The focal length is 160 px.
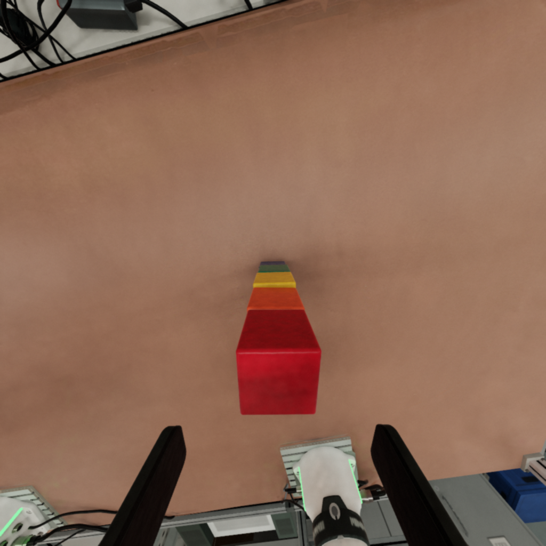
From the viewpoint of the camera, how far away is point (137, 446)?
47.6 centimetres

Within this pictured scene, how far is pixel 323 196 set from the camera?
12.00 inches

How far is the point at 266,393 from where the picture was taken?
9.6 centimetres

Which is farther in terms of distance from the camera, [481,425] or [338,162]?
[481,425]

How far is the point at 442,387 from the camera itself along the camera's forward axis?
1.400 feet

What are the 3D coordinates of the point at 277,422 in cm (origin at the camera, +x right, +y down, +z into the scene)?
(1.3, 42.2, 45.5)

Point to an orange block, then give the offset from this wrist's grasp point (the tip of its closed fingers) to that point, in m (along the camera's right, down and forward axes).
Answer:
[286, 297], offset (0.011, -0.047, 0.073)

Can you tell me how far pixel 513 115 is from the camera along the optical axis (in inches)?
10.81

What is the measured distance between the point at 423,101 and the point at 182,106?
40.2cm

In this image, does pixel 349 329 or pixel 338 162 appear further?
pixel 349 329

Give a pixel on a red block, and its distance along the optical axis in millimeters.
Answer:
[278,352], 89 millimeters

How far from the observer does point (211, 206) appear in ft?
1.01

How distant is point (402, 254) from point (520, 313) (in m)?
0.33

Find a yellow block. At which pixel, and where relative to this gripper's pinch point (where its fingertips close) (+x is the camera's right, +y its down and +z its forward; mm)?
(266, 281), offset (-10, -61, 107)

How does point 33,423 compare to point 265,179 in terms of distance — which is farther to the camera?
point 33,423

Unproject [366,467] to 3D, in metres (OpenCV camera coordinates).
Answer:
(0.294, 0.615, 0.509)

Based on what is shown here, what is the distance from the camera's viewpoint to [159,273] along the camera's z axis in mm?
341

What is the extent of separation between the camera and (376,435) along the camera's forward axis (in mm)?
70

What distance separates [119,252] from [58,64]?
299 mm

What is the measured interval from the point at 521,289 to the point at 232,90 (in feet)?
2.32
